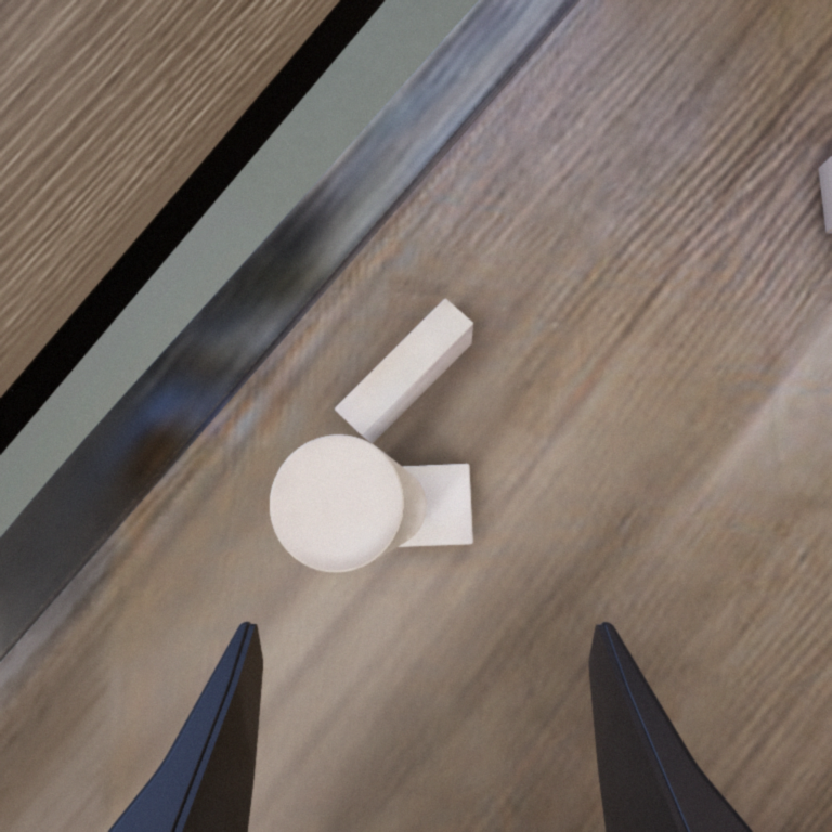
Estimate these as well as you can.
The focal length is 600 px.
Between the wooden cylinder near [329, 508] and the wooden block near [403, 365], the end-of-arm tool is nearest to the wooden cylinder.
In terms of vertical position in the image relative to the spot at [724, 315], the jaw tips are further down.
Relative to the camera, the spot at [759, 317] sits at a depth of 25.2 centimetres.
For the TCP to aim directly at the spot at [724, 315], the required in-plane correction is 12.8 centimetres to the right and 1.1 centimetres up.
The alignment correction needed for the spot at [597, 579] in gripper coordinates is 7.1 centimetres to the right and 7.8 centimetres down.
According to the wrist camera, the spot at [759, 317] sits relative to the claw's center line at 1.0 centimetres up.
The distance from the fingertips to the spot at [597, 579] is 14.5 centimetres.
